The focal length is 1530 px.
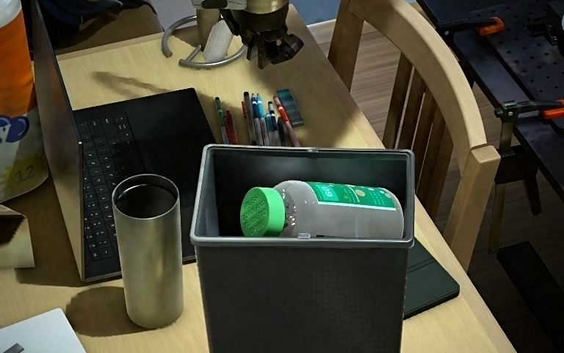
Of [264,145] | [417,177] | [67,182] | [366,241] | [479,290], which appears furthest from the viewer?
[479,290]

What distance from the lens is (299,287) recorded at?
153.8 centimetres

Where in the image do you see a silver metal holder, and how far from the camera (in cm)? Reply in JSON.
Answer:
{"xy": [204, 65], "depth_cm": 229.3}

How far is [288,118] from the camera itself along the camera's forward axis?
219.7 cm

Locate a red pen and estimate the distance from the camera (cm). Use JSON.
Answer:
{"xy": [230, 129], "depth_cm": 217.5}

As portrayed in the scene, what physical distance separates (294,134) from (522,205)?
111.3cm

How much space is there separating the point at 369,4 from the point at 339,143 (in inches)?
9.56

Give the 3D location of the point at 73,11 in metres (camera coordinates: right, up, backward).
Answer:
(-0.373, 0.295, -2.740)

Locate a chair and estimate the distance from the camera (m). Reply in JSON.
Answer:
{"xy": [444, 73], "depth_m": 2.123}

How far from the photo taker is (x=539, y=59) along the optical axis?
2.27 meters

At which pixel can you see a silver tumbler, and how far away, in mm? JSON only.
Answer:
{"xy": [153, 254], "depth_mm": 1811}

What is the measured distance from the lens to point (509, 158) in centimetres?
220.0

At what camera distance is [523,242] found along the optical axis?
2966 millimetres

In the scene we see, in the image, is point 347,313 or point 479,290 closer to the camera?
point 347,313

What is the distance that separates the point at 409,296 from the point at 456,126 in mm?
282

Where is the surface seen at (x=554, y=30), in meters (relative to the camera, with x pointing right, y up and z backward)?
(0.412, 0.220, -2.310)

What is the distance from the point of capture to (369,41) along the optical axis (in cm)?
359.4

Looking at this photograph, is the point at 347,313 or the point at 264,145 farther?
the point at 264,145

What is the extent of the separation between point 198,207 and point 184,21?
888 mm

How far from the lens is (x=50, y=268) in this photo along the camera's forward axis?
198.4 cm

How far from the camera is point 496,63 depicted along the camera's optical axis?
2.28 meters
